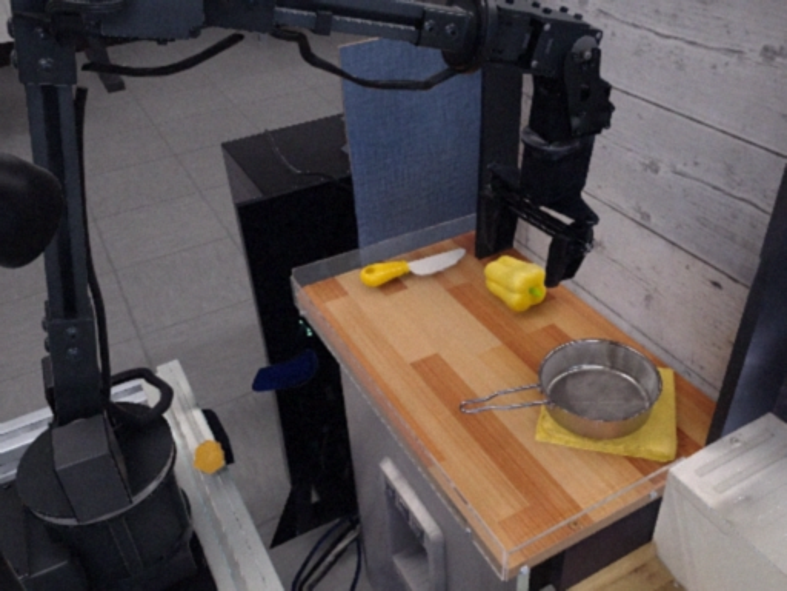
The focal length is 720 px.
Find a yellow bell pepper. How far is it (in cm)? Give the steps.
Location: (517, 282)
Endpoints: (497, 260), (539, 302)
Size in the image = sqrt((539 - 497)^2 + (302 - 260)^2) = 59 px
Actual size: about 6.0 cm
Depth = focal length * actual size / size in the image = 720 * 6.0 / 59 = 73.2 cm
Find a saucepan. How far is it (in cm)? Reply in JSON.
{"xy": [577, 399], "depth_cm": 61.4}
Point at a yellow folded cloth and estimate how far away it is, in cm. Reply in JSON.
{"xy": [655, 434], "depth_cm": 57.6}
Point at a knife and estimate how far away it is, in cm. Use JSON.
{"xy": [428, 263], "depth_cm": 79.6}
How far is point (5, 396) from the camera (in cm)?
144.9
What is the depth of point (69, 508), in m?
0.425
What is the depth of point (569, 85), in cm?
44.8
